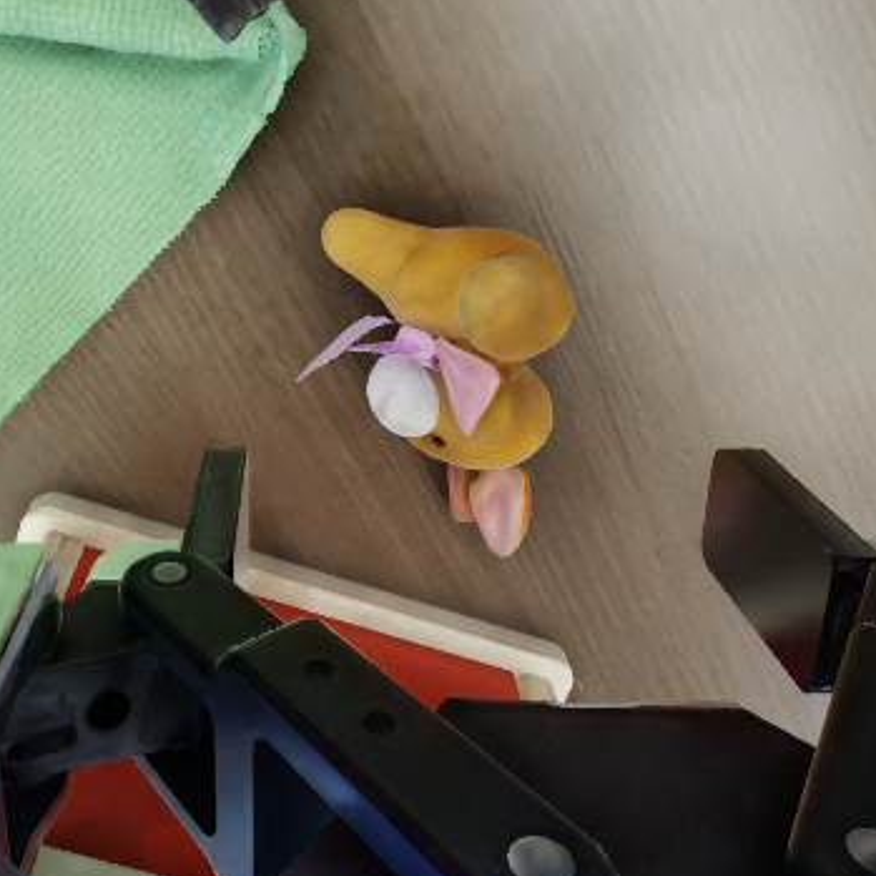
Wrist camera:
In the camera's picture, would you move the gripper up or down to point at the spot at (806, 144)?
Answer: I'd say up.
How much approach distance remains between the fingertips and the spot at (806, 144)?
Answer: About 56 mm.
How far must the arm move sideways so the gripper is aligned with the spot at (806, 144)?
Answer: Looks like 80 mm to the right.
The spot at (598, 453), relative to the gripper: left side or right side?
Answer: Confirmed: right.
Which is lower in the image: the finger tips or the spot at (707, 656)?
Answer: The spot at (707, 656) is lower in the image.
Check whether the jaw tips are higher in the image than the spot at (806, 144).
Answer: No.
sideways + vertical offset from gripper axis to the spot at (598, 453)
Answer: Move 43 mm to the right and 24 mm down.
